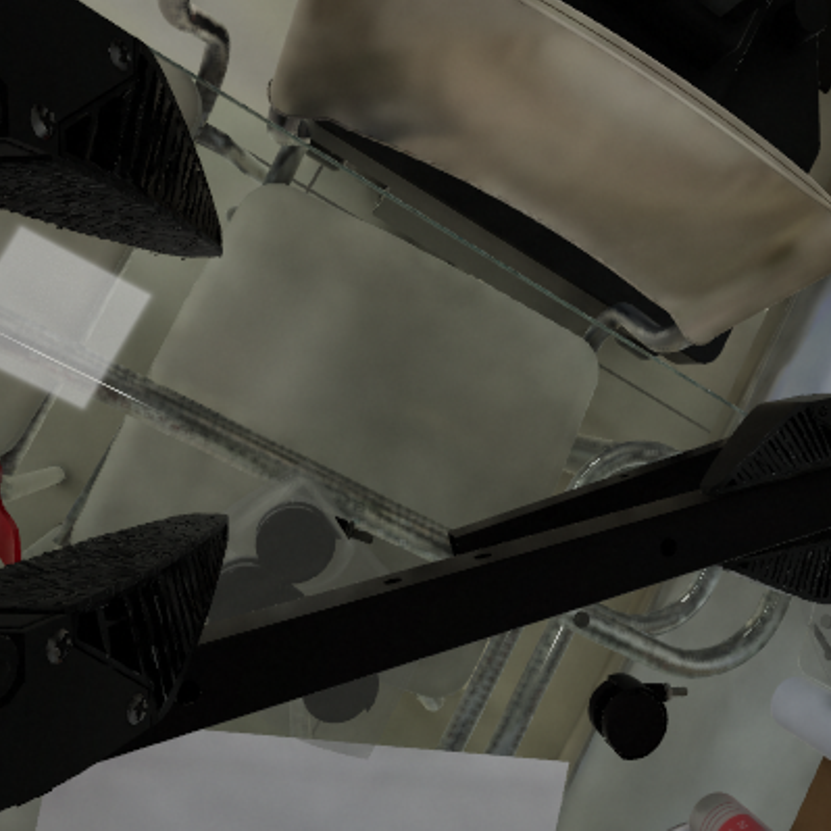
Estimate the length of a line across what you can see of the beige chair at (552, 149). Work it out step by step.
Physical size: about 36.2 cm
Endpoints: (289, 25), (822, 277)
Size in pixels = sqrt((822 - 289)^2 + (277 - 25)^2) = 590 px
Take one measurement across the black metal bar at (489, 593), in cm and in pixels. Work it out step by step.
Physical size: about 3.1 cm
Endpoints: (476, 550), (502, 632)
Size in pixels = sqrt((502 - 476)^2 + (632 - 550)^2) = 86 px
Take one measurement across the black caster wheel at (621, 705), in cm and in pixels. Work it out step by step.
Physical size: about 4.9 cm
Endpoints: (595, 691), (666, 729)
Size in pixels = sqrt((666 - 595)^2 + (729 - 691)^2) = 81 px
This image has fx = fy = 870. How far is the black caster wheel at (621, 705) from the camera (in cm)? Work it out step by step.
Distance = focal length * physical size / size in pixels = 870 * 4.9 / 81 = 52.6 cm
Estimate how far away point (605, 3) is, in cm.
101.5
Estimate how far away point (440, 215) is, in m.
1.046
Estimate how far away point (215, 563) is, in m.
0.177
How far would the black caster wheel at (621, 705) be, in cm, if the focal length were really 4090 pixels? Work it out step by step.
Distance = focal length * physical size / size in pixels = 4090 * 4.9 / 81 = 247.4 cm
